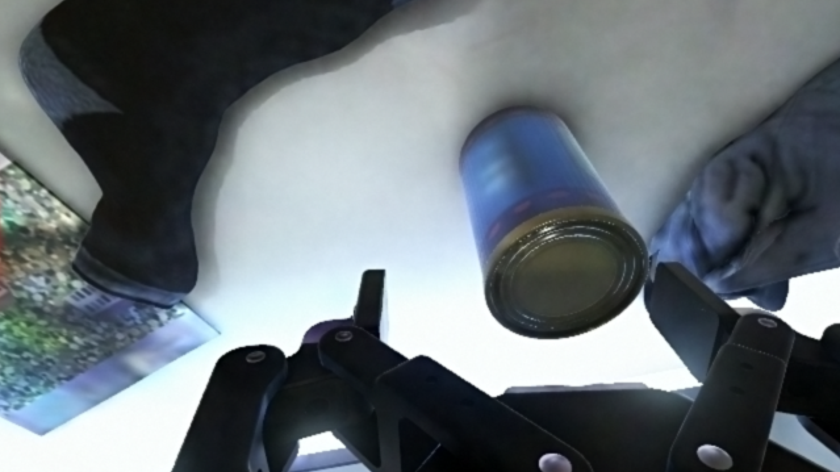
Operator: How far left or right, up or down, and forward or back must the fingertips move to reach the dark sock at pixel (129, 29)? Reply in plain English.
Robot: Using the gripper's own axes, the move from the fingertips to the dark sock is 16.3 cm left, 7.8 cm up and 10.5 cm forward.
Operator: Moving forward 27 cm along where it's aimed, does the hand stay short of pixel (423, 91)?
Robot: No
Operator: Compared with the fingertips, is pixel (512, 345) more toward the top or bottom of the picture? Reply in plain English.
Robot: Pixel (512, 345) is nearer the bottom of the picture than the fingertips.
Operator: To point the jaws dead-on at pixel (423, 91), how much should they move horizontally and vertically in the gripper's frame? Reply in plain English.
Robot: You point straight at pixel (423, 91) after moving 2.9 cm left and 4.7 cm up.
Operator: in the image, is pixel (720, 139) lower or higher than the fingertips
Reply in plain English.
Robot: In the image, pixel (720, 139) appears higher than the fingertips.
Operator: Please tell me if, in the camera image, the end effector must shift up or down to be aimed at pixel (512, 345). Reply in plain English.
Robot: To be aimed dead at pixel (512, 345), I should move in my camera view down.
